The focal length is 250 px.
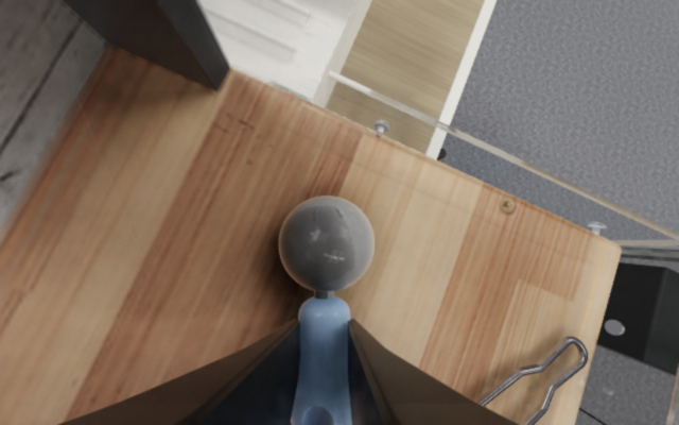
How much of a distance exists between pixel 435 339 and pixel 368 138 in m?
0.093

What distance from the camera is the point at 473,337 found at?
0.369 feet

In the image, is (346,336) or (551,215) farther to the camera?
(551,215)

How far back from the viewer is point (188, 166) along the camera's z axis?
104mm

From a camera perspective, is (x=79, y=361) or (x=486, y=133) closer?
(x=79, y=361)

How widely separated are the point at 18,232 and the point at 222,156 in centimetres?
7.9

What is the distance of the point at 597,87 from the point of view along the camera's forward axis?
0.846 metres

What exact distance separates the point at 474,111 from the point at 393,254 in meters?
0.854

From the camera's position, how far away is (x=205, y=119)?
4.19 inches

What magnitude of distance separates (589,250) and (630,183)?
3.622ft

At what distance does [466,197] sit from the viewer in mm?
117

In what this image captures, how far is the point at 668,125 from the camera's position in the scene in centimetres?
86.7

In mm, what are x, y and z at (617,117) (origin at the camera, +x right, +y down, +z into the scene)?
(933, -318, 846)

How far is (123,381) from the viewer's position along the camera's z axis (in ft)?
0.314

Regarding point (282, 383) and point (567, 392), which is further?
point (567, 392)

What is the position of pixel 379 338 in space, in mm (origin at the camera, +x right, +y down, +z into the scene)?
(17, 54, 108)

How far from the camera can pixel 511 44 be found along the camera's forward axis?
822 mm

